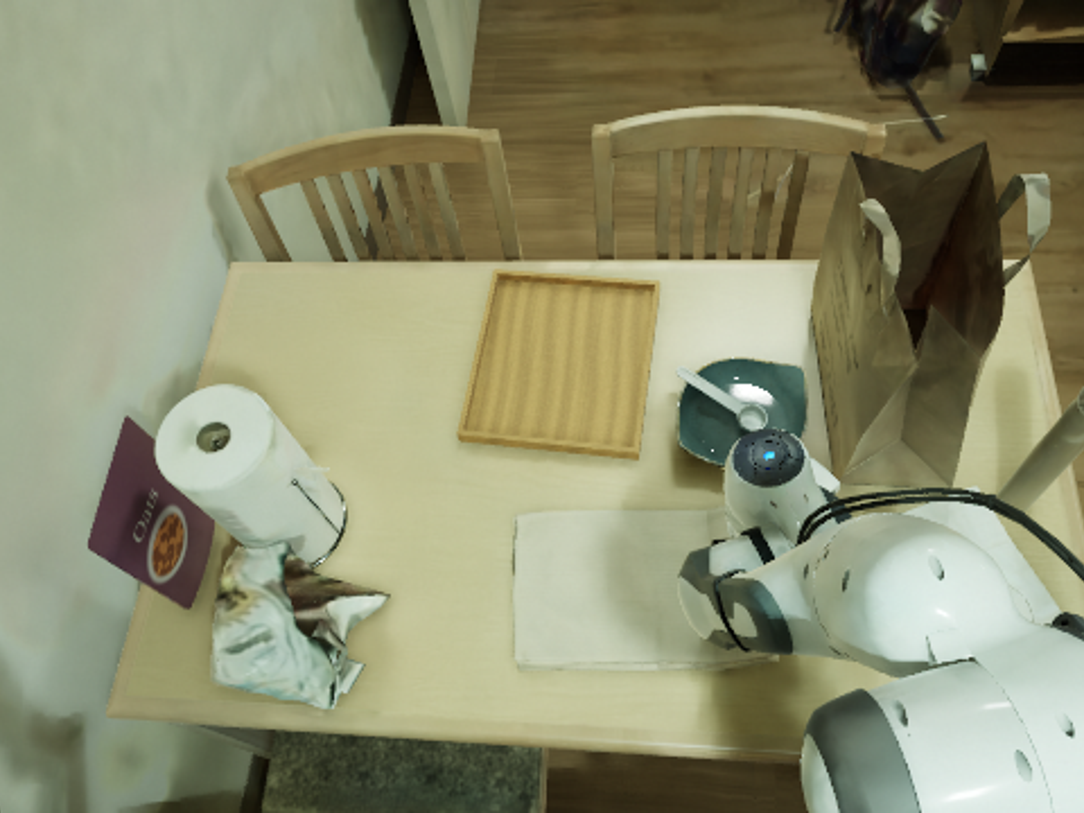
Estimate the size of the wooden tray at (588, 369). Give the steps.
Physical span ~ 25.1 cm
Edge pixels: (483, 352), (643, 369)
Span in the image = sqrt((643 - 483)**2 + (369 - 352)**2) = 161 px
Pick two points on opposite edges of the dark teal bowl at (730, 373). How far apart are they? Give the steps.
Physical span ~ 16.5 cm
Edge pixels: (697, 370), (808, 405)
Span in the image = sqrt((808 - 697)**2 + (405 - 370)**2) = 116 px
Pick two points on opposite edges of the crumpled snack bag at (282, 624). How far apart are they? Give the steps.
Physical span ~ 18.2 cm
Edge pixels: (214, 600), (347, 648)
Span in the image = sqrt((347 - 214)**2 + (648 - 600)**2) = 141 px
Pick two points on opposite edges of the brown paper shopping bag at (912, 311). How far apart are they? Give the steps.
Physical span ~ 45.0 cm
Edge pixels: (862, 485), (959, 153)
Span in the image = sqrt((959 - 862)**2 + (485 - 153)**2) = 346 px
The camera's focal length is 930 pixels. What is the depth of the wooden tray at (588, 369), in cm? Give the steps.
Distance from the camera = focal length * physical span / span in the image = 930 * 25.1 / 161 = 145.0 cm
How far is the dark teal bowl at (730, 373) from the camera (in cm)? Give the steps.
Distance from the camera = focal length * physical span / span in the image = 930 * 16.5 / 116 = 132.3 cm
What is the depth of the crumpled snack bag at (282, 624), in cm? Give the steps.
Distance from the camera = focal length * physical span / span in the image = 930 * 18.2 / 141 = 120.0 cm
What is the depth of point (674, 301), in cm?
147.2
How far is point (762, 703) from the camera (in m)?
1.18
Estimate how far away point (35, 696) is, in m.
1.22
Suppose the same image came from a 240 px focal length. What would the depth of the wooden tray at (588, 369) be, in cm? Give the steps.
Distance from the camera = focal length * physical span / span in the image = 240 * 25.1 / 161 = 37.4 cm
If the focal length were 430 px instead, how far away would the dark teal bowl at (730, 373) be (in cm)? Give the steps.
Distance from the camera = focal length * physical span / span in the image = 430 * 16.5 / 116 = 61.2 cm
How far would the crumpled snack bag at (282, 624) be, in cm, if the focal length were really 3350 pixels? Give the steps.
Distance from the camera = focal length * physical span / span in the image = 3350 * 18.2 / 141 = 432.4 cm
